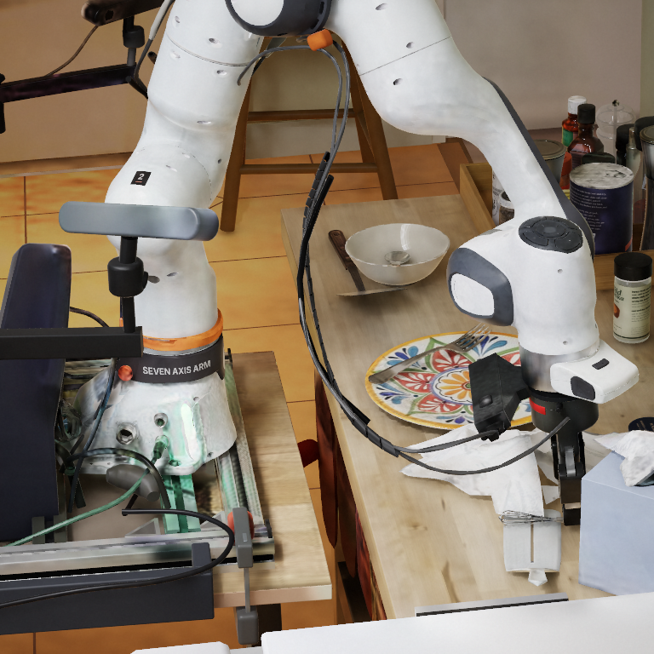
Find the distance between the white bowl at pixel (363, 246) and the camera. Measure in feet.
11.1 feet
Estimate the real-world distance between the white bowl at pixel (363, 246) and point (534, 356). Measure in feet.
2.6 feet
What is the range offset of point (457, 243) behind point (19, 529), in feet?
2.0 feet
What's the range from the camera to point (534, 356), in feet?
8.7 feet
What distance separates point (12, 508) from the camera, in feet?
9.4 feet
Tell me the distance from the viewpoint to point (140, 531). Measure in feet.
9.4 feet
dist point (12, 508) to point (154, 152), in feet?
1.5 feet
